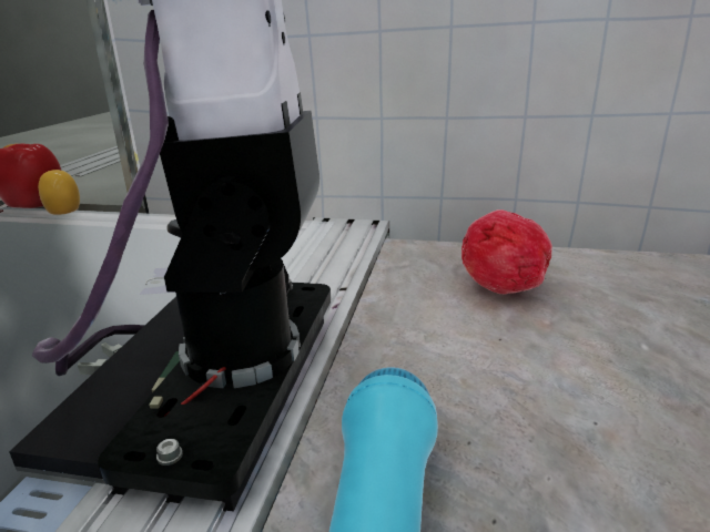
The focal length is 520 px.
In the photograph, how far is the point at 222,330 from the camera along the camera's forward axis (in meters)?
0.283

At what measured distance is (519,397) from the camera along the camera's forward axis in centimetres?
31.1

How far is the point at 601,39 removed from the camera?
490 mm

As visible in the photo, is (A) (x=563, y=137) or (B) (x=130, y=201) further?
(A) (x=563, y=137)

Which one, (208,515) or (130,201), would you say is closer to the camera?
(130,201)

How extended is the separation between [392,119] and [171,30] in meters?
0.356

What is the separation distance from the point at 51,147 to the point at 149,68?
1004mm

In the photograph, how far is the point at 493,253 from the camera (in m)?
0.397

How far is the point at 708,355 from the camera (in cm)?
34.5

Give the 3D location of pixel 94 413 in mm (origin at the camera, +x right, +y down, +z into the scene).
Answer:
(-145, 83, 292)

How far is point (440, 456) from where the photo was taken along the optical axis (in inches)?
10.63

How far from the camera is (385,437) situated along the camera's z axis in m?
0.227

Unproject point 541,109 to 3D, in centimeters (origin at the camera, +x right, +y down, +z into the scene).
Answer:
(18.8, -15.8, 52.5)

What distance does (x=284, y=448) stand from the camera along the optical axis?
282 mm

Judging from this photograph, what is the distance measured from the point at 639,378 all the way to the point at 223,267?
26.0 cm

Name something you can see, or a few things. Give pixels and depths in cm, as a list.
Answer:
- light blue tapered cylinder (392, 407): 23.9 cm
- pink red round fruit (511, 258): 39.2 cm

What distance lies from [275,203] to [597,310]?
0.279 meters

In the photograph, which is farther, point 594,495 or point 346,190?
point 346,190
